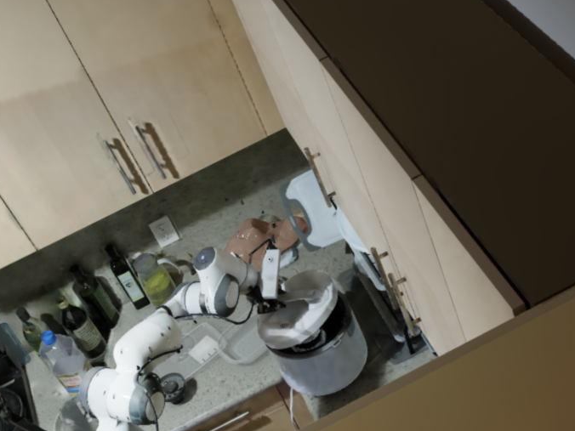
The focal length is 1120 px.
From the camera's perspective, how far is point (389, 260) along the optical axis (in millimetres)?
2429

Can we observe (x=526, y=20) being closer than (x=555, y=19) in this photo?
No

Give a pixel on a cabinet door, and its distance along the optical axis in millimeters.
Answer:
[389, 178], 1891 millimeters

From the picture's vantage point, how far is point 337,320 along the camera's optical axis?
328.2 cm

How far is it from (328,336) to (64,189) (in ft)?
2.862

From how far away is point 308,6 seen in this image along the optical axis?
214.0 centimetres

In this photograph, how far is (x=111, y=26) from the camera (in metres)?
2.825

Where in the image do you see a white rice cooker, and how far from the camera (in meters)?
(304, 320), 3.019 meters

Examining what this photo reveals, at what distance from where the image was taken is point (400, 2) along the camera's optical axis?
6.738ft

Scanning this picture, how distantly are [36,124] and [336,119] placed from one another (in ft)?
3.513

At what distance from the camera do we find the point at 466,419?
1377mm

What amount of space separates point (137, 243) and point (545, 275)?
229.5cm

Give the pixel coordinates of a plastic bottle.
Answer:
(67, 366)

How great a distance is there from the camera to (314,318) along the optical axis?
301.0 cm

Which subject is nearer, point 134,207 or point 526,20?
point 526,20

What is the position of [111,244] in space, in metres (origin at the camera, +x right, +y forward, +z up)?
(-0.569, 3.598, -0.093)

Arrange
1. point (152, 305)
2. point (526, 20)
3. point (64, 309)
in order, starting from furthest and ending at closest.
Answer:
point (152, 305)
point (64, 309)
point (526, 20)

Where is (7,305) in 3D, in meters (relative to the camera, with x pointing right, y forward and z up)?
(-0.903, 3.596, -0.291)

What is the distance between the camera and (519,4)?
1920mm

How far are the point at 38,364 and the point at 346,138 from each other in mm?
1909
